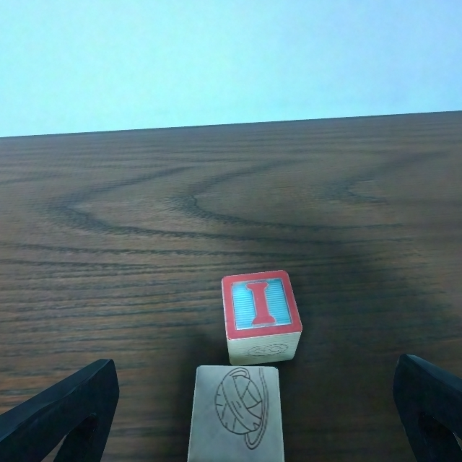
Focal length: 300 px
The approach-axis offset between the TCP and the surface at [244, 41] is 26 cm.
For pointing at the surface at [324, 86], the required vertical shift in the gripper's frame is up.
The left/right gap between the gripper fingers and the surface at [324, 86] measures 9 cm to the right.
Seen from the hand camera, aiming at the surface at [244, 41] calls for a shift up.
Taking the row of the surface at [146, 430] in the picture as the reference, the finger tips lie above it.
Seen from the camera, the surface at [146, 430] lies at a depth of 12 cm.
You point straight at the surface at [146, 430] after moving 4 cm to the left and 5 cm down.
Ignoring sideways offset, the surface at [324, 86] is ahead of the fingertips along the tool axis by 29 cm.
